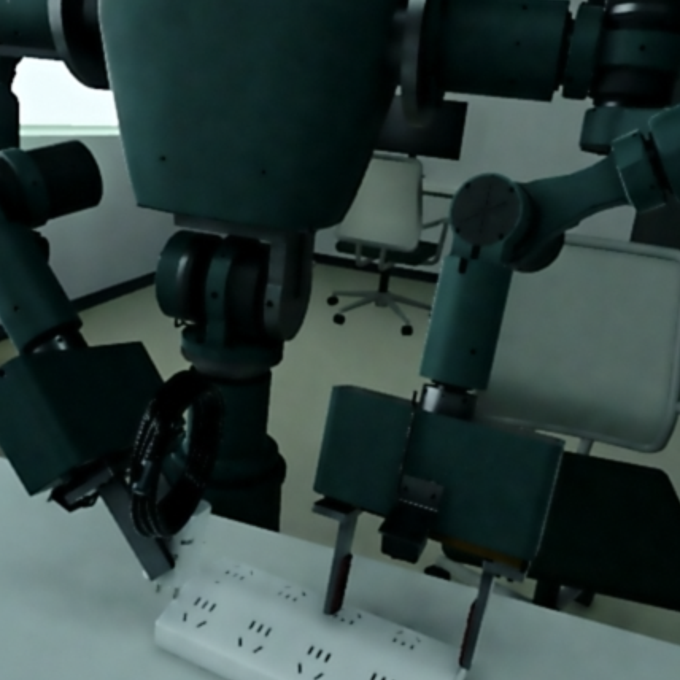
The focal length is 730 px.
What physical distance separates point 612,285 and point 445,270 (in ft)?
4.271

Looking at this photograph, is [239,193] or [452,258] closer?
[452,258]

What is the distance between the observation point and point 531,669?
0.543 meters

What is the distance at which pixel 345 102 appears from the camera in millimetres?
699

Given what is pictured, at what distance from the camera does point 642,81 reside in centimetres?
64.6

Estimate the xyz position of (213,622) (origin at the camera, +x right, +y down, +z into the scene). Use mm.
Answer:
(-88, 197, 513)

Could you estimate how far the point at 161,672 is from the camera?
1.634ft

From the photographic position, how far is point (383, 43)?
0.690 m

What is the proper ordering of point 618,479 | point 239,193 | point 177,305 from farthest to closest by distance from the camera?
point 618,479 → point 177,305 → point 239,193

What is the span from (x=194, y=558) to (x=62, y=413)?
0.440 ft

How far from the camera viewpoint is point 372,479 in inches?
19.05

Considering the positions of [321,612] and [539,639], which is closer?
[321,612]

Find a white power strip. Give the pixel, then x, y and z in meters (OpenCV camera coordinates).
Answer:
[342, 676], at (0.001, 0.218, 0.479)

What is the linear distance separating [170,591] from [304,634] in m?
0.131

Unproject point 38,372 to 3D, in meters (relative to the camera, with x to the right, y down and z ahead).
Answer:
(-0.178, 0.019, 0.429)

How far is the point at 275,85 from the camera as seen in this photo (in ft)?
2.286

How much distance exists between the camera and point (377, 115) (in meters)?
0.744

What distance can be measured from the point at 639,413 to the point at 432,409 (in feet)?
4.300
